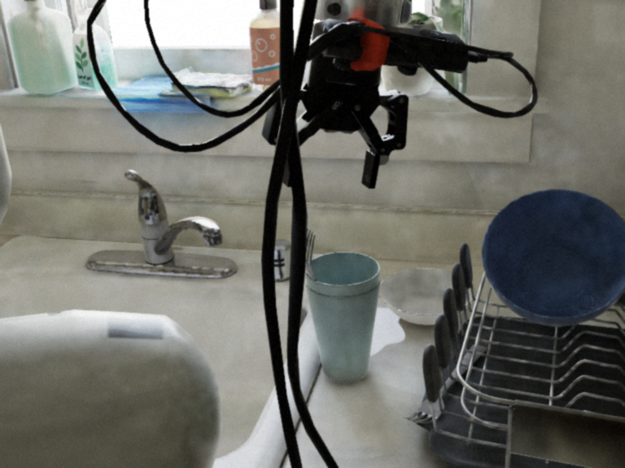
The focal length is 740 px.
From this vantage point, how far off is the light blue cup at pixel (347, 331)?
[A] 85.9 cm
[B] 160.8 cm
[A]
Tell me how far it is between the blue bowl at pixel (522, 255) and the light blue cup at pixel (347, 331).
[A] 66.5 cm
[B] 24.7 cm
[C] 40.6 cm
[B]
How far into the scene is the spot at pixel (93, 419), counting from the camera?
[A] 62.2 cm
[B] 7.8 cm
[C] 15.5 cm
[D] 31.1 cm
[D]
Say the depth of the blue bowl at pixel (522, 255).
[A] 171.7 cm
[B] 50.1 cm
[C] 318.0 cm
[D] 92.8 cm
[D]
